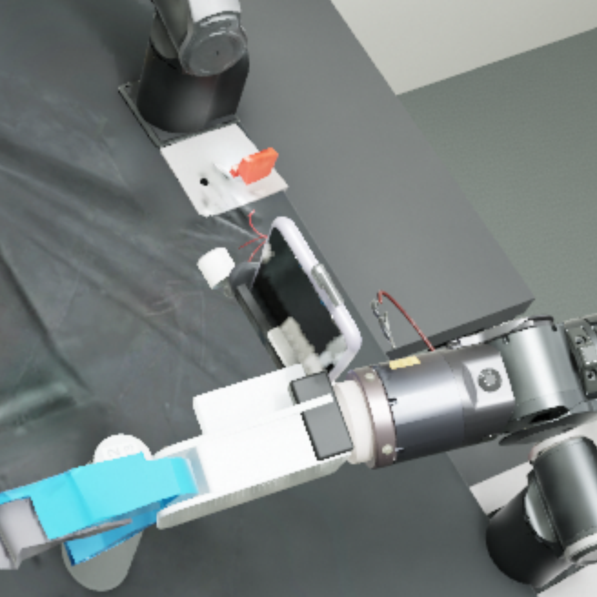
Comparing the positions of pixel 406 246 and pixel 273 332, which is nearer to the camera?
pixel 273 332

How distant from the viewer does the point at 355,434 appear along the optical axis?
0.660 metres

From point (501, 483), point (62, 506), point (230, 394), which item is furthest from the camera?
point (501, 483)

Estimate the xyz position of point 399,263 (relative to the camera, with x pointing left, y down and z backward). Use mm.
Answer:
(-96, -34, -1183)

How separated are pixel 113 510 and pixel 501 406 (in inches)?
8.64

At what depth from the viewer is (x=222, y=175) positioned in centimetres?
117.5

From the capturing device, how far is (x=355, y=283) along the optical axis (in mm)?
1155

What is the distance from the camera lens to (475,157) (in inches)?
92.12

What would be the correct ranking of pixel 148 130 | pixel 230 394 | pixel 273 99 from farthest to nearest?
pixel 273 99, pixel 148 130, pixel 230 394

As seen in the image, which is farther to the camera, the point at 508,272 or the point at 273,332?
the point at 508,272

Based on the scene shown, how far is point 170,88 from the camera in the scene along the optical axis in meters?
1.139

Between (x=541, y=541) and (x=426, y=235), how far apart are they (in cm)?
36.5

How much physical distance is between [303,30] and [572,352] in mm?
729

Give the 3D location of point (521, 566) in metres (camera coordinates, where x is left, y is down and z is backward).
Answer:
(-0.183, 0.219, -0.992)

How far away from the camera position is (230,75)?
116.5 centimetres

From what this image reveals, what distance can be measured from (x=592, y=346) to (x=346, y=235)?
1.731ft

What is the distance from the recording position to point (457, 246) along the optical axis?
3.984ft

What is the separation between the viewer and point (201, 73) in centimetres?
110.4

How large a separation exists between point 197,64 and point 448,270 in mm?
309

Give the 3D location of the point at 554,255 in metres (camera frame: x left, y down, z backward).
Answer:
(-0.464, -0.077, -2.251)

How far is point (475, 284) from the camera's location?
3.913 feet

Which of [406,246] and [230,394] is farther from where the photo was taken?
[406,246]
